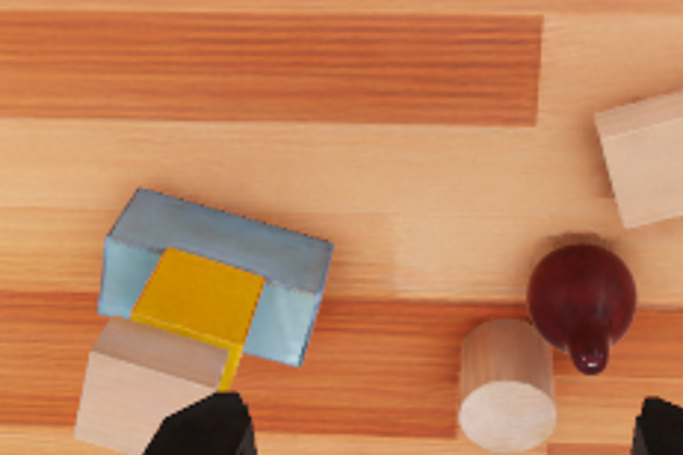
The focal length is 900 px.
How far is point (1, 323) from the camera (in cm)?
29.7
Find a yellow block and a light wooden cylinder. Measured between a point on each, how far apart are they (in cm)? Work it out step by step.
Yellow block: at (199, 302), depth ≈ 22.7 cm
Light wooden cylinder: at (524, 409), depth ≈ 26.4 cm
Offset across the image ≈ 9.2 cm
Depth offset = 26.4 − 22.7 = 3.7 cm
Total distance = √(offset across the image² + depth offset²) = √(9.2² + 3.7²) = 9.9 cm
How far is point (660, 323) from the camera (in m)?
0.282
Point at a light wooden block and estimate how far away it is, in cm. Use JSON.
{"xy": [646, 161], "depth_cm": 23.4}
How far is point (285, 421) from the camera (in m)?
0.314
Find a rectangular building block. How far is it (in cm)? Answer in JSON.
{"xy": [273, 320], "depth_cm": 25.3}
